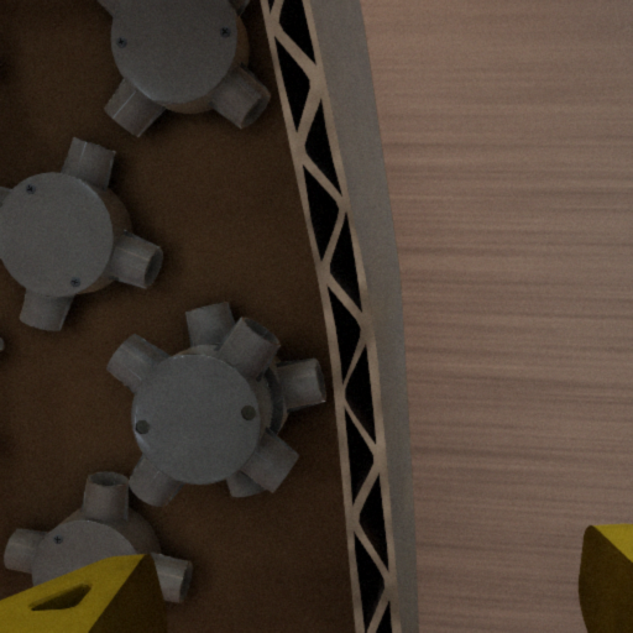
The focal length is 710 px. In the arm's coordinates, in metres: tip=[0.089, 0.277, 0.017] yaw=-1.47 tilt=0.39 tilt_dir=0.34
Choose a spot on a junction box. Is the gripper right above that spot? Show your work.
Junction box: pixel (307, 373)
Where the gripper would land: (387, 406)
Offset right in the image ≈ -0.046 m
Offset up in the image ≈ -0.020 m, ignoring height (the point only appears above the landing spot because of the viewpoint)
Image right, in the arm's axes = (cos(yaw), sin(yaw)) = (cos(-1.47), sin(-1.47)) = (0.101, -0.995)
Image up, in the arm's axes = (-sin(yaw), cos(yaw)) = (0.995, 0.101)
Move = offset right × image right + offset up × image up = -0.046 × (0.101, -0.995) + (-0.020) × (0.995, 0.101) = (-0.025, 0.044) m
New position = tip + move = (0.089, 0.277) + (-0.025, 0.044) = (0.064, 0.321) m
Distance to move = √((-0.025)² + 0.044²) = 0.051 m
Lined up (within 0.02 m)? 0.051 ≥ 0.02, so no
